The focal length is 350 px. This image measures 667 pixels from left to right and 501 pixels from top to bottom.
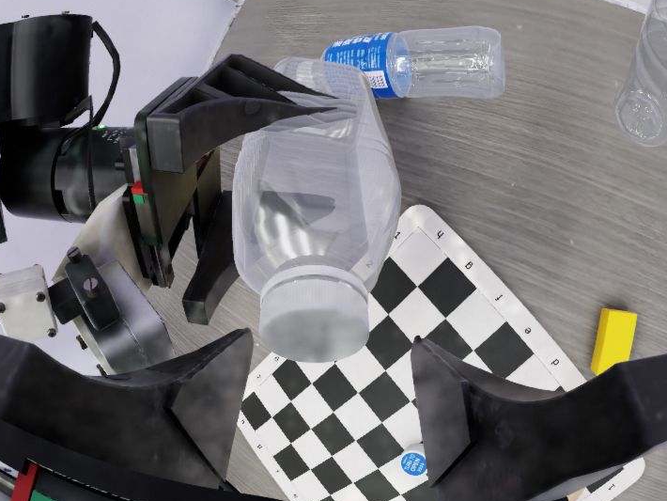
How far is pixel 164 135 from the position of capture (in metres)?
0.105

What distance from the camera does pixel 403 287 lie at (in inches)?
12.01

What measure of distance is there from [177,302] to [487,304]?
39.5 centimetres

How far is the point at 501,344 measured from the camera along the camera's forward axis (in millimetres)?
259

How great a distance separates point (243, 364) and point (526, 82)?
317 mm

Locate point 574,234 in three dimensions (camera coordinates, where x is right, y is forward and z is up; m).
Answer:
(0.195, 0.239, 0.014)

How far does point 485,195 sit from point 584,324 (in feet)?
0.450

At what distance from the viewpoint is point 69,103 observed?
139mm

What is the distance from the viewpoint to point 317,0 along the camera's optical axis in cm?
38.6

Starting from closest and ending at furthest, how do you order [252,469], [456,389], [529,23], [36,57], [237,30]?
[456,389] < [36,57] < [529,23] < [252,469] < [237,30]

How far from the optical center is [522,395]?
66 millimetres

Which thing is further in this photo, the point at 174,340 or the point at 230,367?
the point at 174,340

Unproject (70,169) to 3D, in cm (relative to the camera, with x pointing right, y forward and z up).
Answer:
(-13.2, 14.0, 4.1)

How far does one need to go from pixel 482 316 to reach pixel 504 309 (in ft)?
0.065

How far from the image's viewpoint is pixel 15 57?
0.345 feet

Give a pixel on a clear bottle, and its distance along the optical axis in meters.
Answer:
[430,66], 0.250 meters

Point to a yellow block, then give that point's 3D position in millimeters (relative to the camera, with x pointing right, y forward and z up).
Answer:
(617, 329), at (209, 195, -57)

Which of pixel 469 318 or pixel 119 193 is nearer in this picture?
pixel 119 193

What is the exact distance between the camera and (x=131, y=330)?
9.8 centimetres
